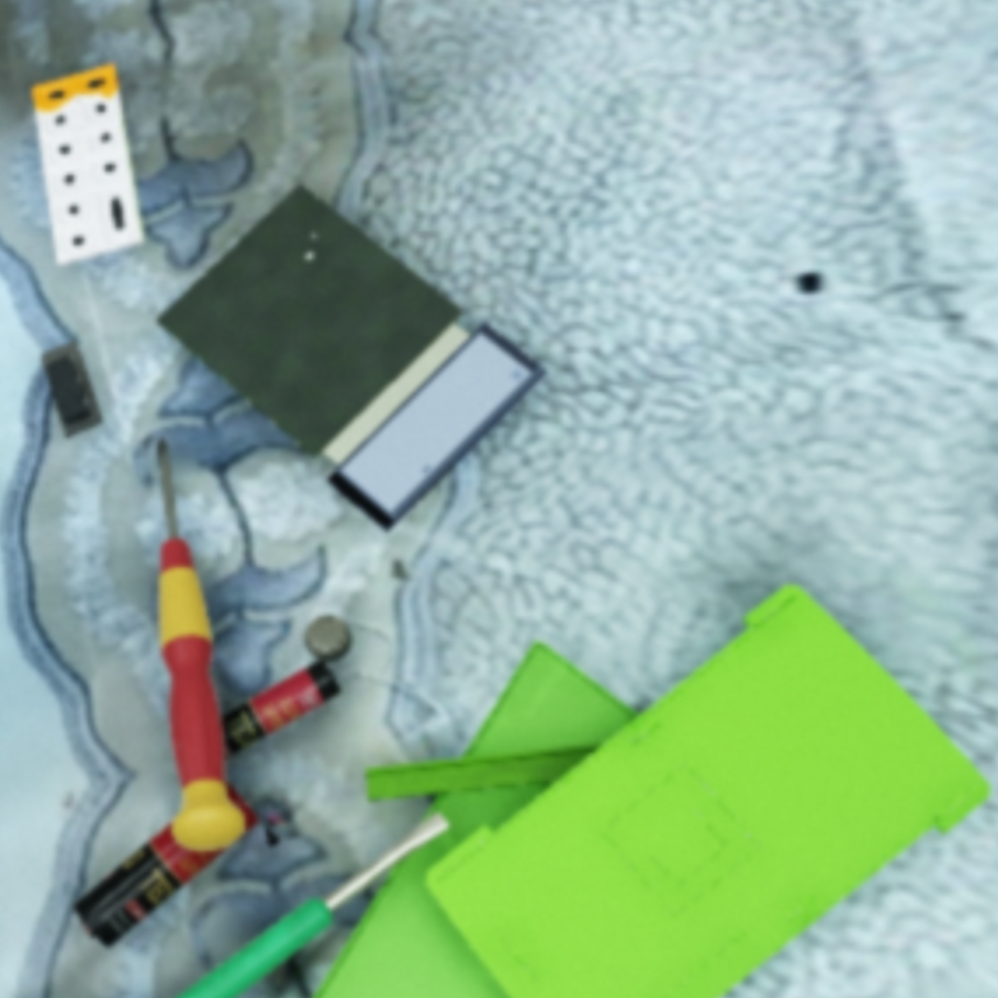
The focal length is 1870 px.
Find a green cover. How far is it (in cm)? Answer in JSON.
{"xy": [793, 803], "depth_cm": 42.6}
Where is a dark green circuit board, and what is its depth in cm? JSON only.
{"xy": [271, 320], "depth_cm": 50.8}
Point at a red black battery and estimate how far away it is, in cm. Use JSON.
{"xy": [117, 891], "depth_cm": 44.2}
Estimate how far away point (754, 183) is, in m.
0.50
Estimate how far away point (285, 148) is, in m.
0.54
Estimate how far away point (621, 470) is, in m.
0.47
